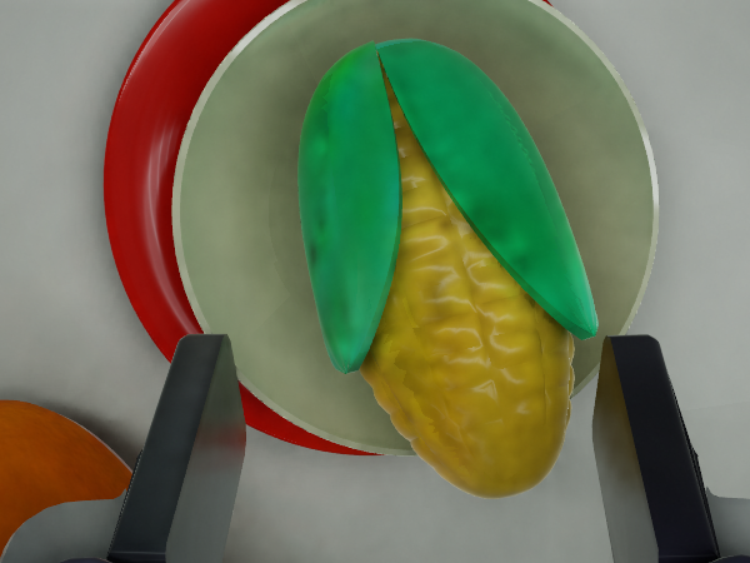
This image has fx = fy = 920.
How much left-right adjustment before the fingers are lined up with the surface at (x=681, y=158)? -> Right: 56 mm
How much left-right adjustment before the fingers are lined up with the surface at (x=223, y=69)? -> Left: 31 mm
Looking down the gripper's axis, how far ahead of the tips is the surface at (x=223, y=69)? -> 38 mm
What's the remaining forward stroke to the surface at (x=681, y=158)? -> 78 mm
